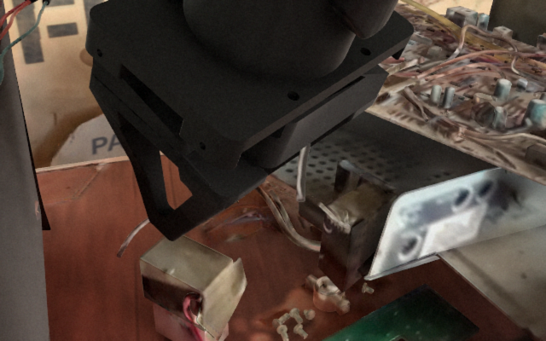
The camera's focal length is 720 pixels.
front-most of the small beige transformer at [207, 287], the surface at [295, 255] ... small beige transformer at [207, 287]
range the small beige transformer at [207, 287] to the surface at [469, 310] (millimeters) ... 149
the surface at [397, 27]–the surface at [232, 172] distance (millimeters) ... 83
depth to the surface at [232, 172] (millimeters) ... 230
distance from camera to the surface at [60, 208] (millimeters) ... 470
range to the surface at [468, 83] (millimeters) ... 392
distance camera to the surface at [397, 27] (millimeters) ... 259
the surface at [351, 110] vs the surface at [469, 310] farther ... surface at [469, 310]
